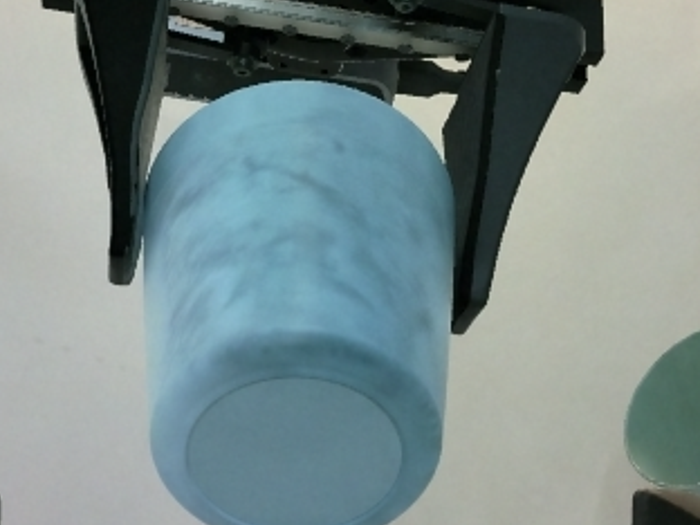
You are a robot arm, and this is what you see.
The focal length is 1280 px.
What distance is the spot at (x=59, y=104) from the camera at?
A) 174.2 cm B) 82.8 cm
B
Compute the norm of the vector from the blue cup at pixel (x=297, y=445) to the spot at (x=140, y=393).
A) 52.7 cm B) 82.9 cm
A
Please tell me the depth of the blue cup at pixel (x=297, y=445) as seen from the camera.
A) 11.7 cm B) 24.5 cm C) 51.1 cm
B
